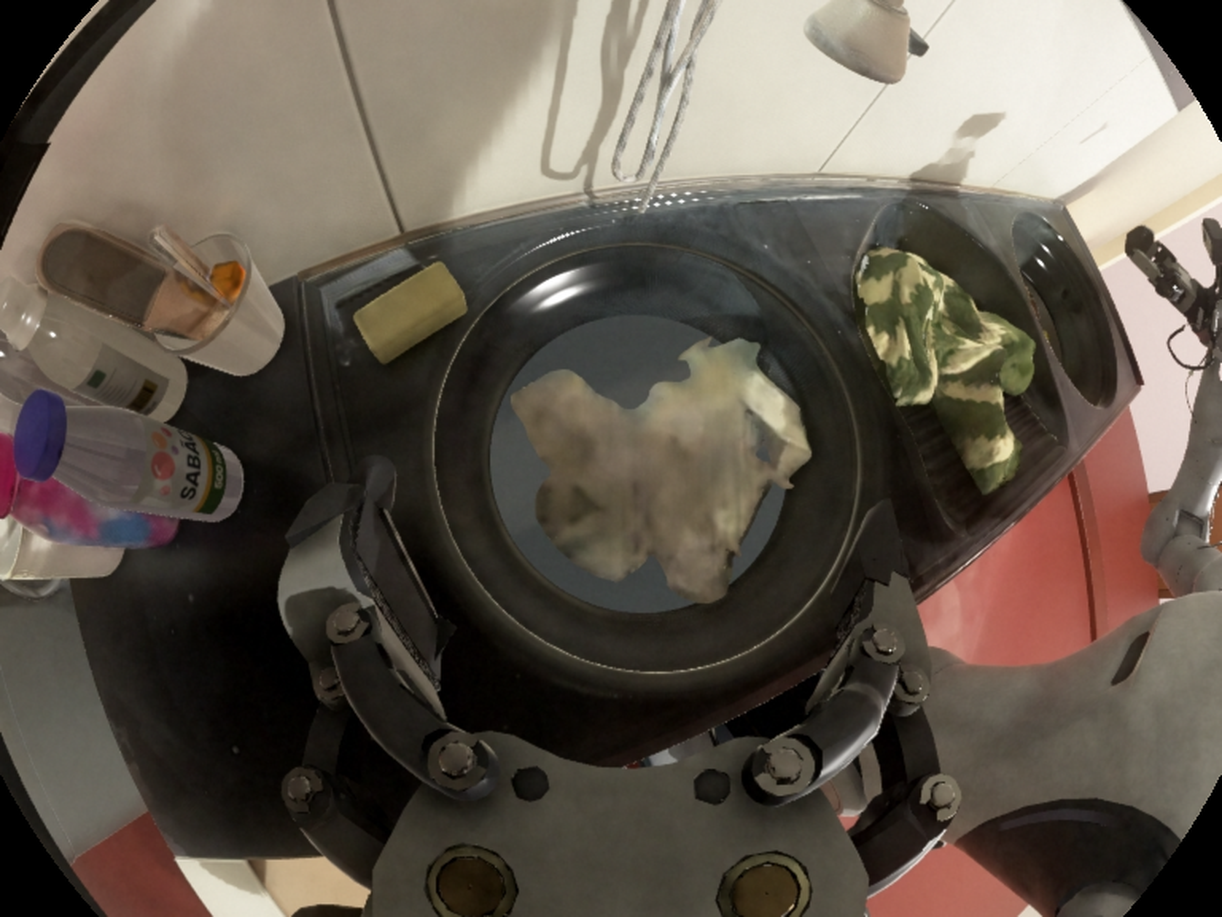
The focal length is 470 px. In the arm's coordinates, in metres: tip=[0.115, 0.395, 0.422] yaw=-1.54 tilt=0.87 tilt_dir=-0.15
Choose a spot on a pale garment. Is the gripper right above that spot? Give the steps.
Pale garment: pixel (702, 475)
Going straight down, the gripper lands at: (560, 528)
Error right in the image: about 0.150 m
Error up in the image: about 0.057 m
Image right, in the arm's axes = (cos(yaw), sin(yaw)) = (cos(-1.54), sin(-1.54)) = (0.031, -1.000)
Image up, in the arm's axes = (-sin(yaw), cos(yaw)) = (1.000, 0.031)
Move = error right * image right + error up * image up = 0.150 * (0.031, -1.000) + 0.057 * (1.000, 0.031) = (0.062, -0.148) m
Goal = tip + move = (0.115, 0.395) + (0.062, -0.148) = (0.177, 0.247) m
Distance to move = sqrt(0.062^2 + (-0.148)^2) = 0.160 m
Lined up (within 0.02 m)? 0.160 >= 0.02, so no
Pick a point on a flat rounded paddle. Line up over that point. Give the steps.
Flat rounded paddle: pixel (120, 268)
Going straight down, the gripper lands at: (560, 528)
Error right in the image: about -0.352 m
Error up in the image: about 0.154 m
Image right, in the arm's axes = (cos(yaw), sin(yaw)) = (cos(-1.54), sin(-1.54)) = (0.031, -1.000)
Image up, in the arm's axes = (-sin(yaw), cos(yaw)) = (1.000, 0.031)
Move = error right * image right + error up * image up = -0.352 * (0.031, -1.000) + 0.154 * (1.000, 0.031) = (0.143, 0.357) m
Goal = tip + move = (0.115, 0.395) + (0.143, 0.357) = (0.258, 0.752) m
Distance to move = sqrt(0.143^2 + 0.357^2) = 0.385 m
Lined up already (within 0.02 m)? 0.385 >= 0.02, so no
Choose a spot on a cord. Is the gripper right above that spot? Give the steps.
Cord: pixel (677, 128)
Going straight down, the gripper lands at: (560, 528)
Error right in the image: about 0.059 m
Error up in the image: about 0.275 m
Image right, in the arm's axes = (cos(yaw), sin(yaw)) = (cos(-1.54), sin(-1.54)) = (0.031, -1.000)
Image up, in the arm's axes = (-sin(yaw), cos(yaw)) = (1.000, 0.031)
Move = error right * image right + error up * image up = 0.059 * (0.031, -1.000) + 0.275 * (1.000, 0.031) = (0.277, -0.050) m
Goal = tip + move = (0.115, 0.395) + (0.277, -0.050) = (0.392, 0.345) m
Distance to move = sqrt(0.277^2 + (-0.050)^2) = 0.281 m
Lined up (within 0.02 m)? 0.281 >= 0.02, so no
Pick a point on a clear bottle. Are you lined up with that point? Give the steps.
Clear bottle: pixel (104, 457)
Going straight down, the gripper lands at: (560, 528)
Error right in the image: about -0.284 m
Error up in the image: about 0.014 m
Image right, in the arm's axes = (cos(yaw), sin(yaw)) = (cos(-1.54), sin(-1.54)) = (0.031, -1.000)
Image up, in the arm's axes = (-sin(yaw), cos(yaw)) = (1.000, 0.031)
Move = error right * image right + error up * image up = -0.284 * (0.031, -1.000) + 0.014 * (1.000, 0.031) = (0.005, 0.284) m
Goal = tip + move = (0.115, 0.395) + (0.005, 0.284) = (0.120, 0.679) m
Distance to move = sqrt(0.005^2 + 0.284^2) = 0.284 m
Lined up (within 0.02 m)? 0.284 >= 0.02, so no
